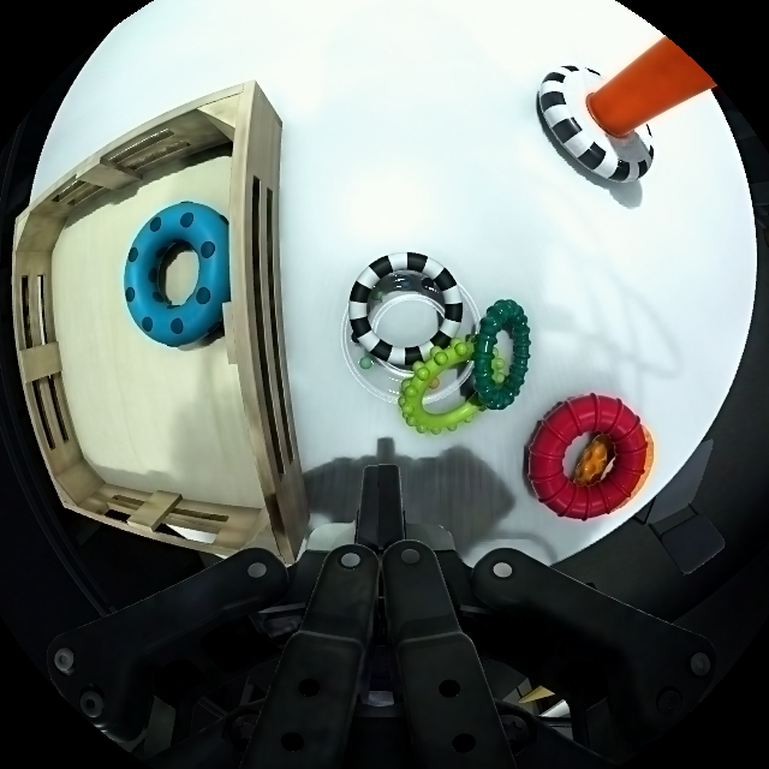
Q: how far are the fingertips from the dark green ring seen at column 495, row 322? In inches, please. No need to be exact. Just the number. 4
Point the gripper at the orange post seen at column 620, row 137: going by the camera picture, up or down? up
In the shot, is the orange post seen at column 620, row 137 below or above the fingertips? above
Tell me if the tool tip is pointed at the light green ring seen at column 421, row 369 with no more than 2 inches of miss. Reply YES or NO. YES
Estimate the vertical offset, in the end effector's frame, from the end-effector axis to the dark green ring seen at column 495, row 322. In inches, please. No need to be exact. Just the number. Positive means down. -2
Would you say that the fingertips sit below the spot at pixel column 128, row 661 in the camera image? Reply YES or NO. NO
